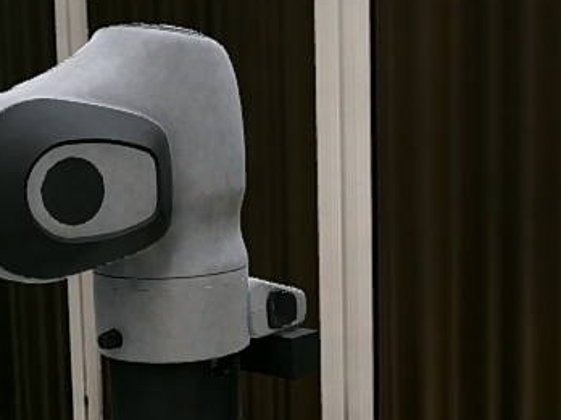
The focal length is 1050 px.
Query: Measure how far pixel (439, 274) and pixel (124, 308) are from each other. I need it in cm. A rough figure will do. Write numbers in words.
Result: sixty-five centimetres
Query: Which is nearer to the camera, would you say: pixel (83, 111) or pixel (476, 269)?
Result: pixel (83, 111)
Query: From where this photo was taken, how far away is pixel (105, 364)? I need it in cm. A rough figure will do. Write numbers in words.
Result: one hundred fifty-six centimetres
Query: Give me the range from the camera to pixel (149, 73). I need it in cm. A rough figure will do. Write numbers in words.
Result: fifty-four centimetres
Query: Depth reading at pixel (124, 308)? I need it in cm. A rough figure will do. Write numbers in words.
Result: fifty-five centimetres
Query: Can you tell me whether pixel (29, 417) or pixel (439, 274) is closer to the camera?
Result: pixel (439, 274)
